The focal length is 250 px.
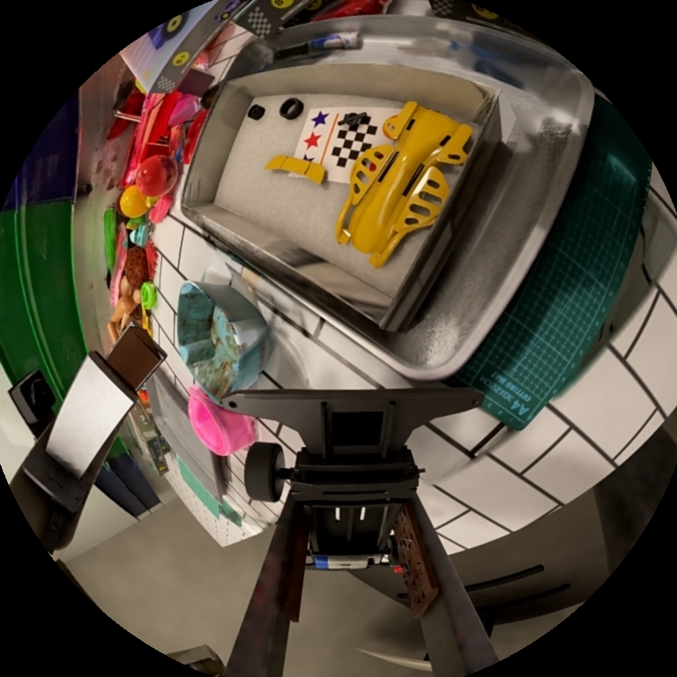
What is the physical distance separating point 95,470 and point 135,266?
392 mm

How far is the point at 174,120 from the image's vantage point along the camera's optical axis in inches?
7.98

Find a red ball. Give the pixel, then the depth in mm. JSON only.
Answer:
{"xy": [157, 180], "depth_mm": 226}

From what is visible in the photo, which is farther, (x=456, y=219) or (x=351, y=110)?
(x=351, y=110)

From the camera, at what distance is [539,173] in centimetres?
7.6

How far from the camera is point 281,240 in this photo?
17.6cm

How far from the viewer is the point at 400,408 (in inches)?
2.54

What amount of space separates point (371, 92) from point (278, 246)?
0.436 ft

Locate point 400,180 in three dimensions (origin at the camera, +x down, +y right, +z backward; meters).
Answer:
(-0.087, 0.034, -0.115)

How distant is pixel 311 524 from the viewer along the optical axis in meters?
0.077

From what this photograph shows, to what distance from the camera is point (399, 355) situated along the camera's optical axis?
13.1 centimetres

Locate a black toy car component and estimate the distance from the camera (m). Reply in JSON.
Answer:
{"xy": [401, 486], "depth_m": 0.065}

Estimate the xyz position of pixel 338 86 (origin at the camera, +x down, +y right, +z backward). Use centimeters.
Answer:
(-18.2, 0.0, -11.4)

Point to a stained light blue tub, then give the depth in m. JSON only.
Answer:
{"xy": [205, 313], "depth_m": 0.263}

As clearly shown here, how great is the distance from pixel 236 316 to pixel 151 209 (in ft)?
1.177

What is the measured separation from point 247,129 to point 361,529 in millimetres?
327

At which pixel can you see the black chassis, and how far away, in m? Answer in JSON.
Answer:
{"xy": [352, 439], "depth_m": 0.068}

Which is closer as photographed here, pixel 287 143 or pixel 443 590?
pixel 443 590

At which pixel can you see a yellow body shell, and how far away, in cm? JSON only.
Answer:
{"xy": [422, 132], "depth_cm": 9.9}

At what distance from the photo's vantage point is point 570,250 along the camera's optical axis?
9.1cm

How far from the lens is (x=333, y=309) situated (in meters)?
0.145

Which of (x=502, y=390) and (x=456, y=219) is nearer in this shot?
(x=456, y=219)
